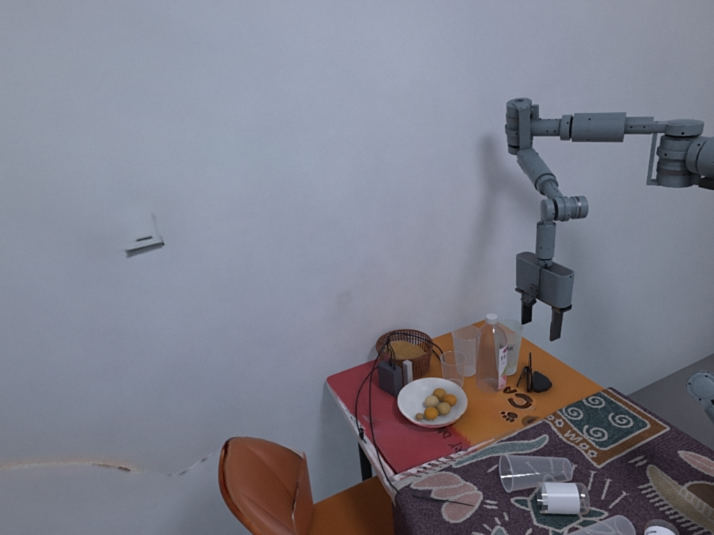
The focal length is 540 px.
From the viewpoint of this photo, the dark power adapter at pixel (394, 376) is 5 ft away.
The photo places the large empty juice bottle at pixel (485, 373) at a depth of 5 ft.
The short plastic tumbler at pixel (451, 369) lies at roughly 5 ft from the camera.
The camera depth at the white label bottle at pixel (574, 499) is 4 ft.
Seen from the camera, point (269, 468) lies at a depth of 4 ft.
The distance from the camera to the frosted clear cup at pixel (518, 467) comes out to 4 ft.
Along the camera's viewing axis, point (441, 412) is 5 ft out.
